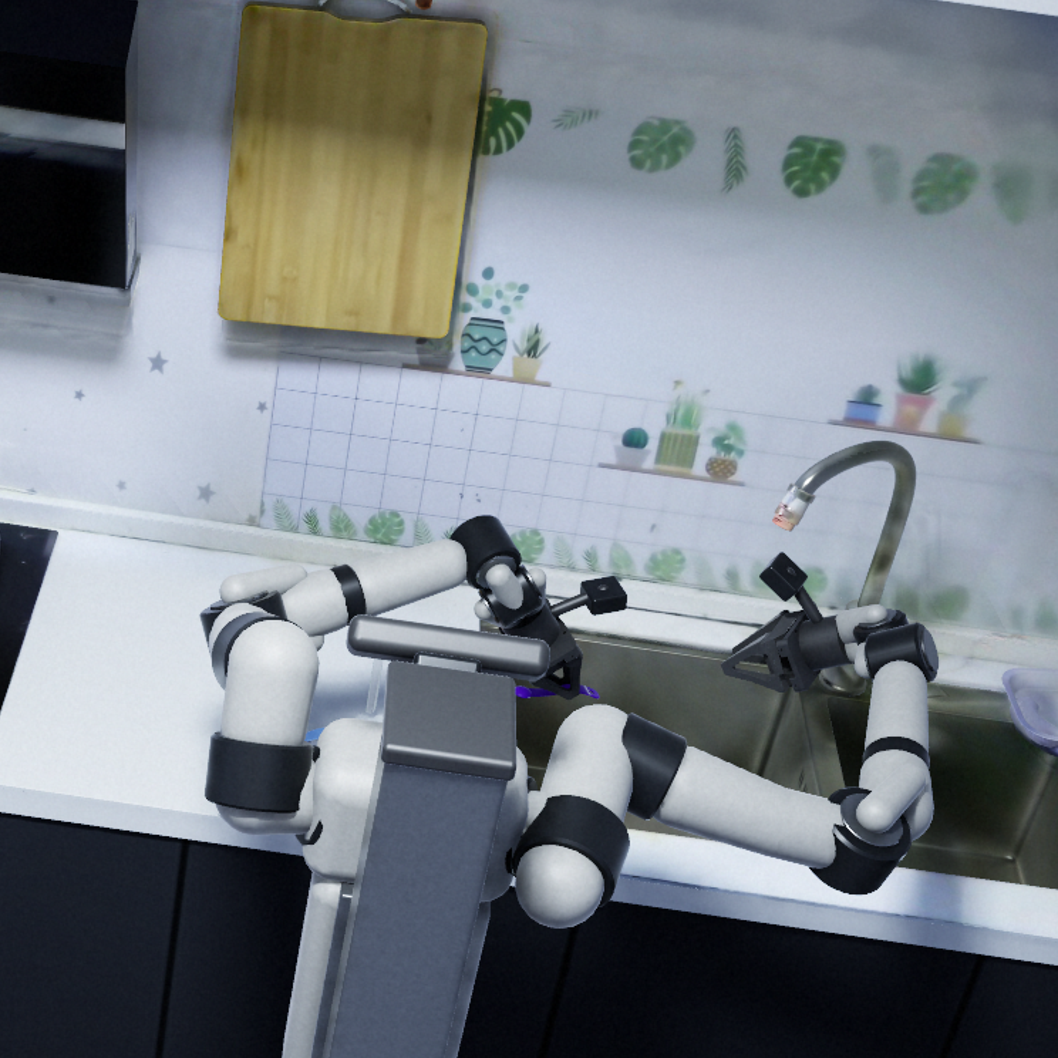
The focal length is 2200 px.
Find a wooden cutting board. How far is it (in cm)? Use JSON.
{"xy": [323, 215], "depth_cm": 251.7}
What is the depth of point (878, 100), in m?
2.43
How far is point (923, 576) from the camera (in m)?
2.76
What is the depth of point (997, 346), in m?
2.58
